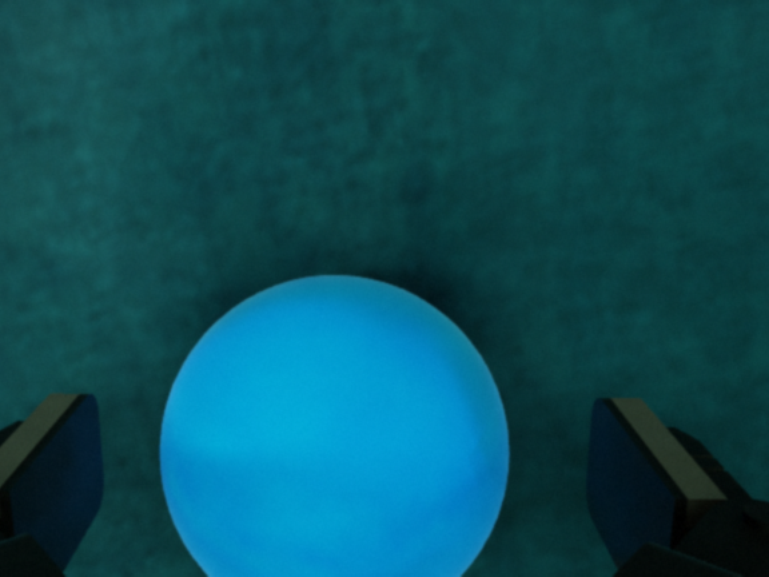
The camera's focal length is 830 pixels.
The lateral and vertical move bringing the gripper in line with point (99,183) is 5 cm left and 4 cm up.
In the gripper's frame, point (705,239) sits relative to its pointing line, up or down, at 3 cm up.
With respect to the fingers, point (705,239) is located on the right.
